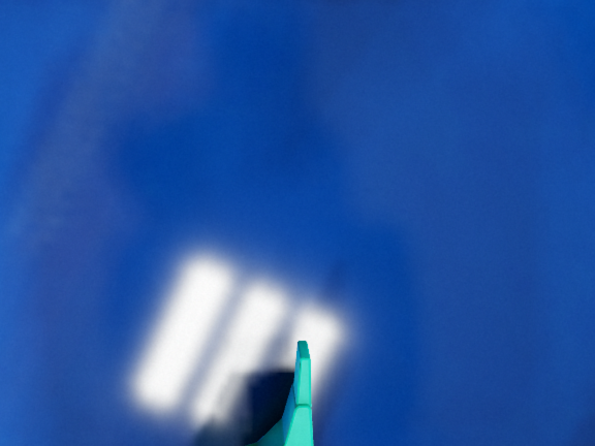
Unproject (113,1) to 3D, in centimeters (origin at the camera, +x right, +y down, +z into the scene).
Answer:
(-2.8, -3.4, 11.3)

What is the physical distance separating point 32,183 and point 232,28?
40 millimetres

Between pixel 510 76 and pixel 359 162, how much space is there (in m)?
0.027

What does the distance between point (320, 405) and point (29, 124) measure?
66mm

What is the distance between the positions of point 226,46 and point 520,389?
0.247ft

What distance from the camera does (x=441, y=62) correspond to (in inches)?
4.66

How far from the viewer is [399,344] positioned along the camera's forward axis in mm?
127

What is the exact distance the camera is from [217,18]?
0.377 feet

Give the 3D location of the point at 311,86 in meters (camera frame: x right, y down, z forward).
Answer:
(0.002, -0.021, 0.118)

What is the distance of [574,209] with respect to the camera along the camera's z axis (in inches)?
4.90

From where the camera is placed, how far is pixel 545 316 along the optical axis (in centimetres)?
12.8

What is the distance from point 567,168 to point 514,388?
38mm

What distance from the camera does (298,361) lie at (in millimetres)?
121

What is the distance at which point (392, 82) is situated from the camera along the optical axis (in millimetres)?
118

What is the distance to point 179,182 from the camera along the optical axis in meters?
0.120

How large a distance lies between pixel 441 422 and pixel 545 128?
52mm

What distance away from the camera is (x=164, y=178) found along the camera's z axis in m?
0.119

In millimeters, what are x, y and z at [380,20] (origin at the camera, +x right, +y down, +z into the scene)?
(13, -31, 116)
